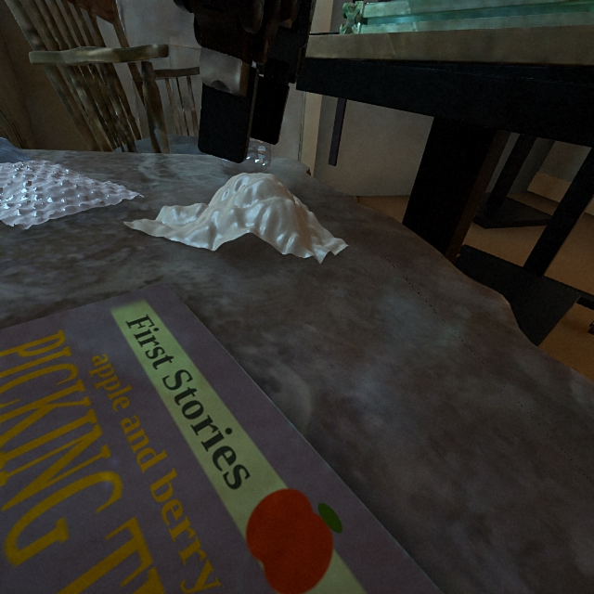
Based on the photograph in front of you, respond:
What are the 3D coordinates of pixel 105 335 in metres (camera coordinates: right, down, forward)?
(-0.076, 0.015, 0.121)

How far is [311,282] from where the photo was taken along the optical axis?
178mm

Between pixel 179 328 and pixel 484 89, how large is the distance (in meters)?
0.394

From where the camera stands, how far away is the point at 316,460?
0.089 meters

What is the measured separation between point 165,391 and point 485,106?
410 mm

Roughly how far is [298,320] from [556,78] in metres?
0.355

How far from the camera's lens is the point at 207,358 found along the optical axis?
0.382 feet

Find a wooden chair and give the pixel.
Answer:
(86,89)

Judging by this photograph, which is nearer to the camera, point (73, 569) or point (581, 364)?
point (73, 569)

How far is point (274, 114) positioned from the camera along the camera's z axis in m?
0.210

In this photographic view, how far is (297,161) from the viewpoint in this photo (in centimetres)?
43.8

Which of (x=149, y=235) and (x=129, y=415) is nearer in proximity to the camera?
(x=129, y=415)

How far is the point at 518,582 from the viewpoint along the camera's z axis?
7.5 centimetres

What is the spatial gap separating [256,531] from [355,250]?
17.8cm

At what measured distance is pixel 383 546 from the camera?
74mm

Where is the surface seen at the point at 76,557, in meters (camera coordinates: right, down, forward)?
(-0.048, 0.057, 0.067)

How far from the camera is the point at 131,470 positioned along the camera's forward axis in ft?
0.269
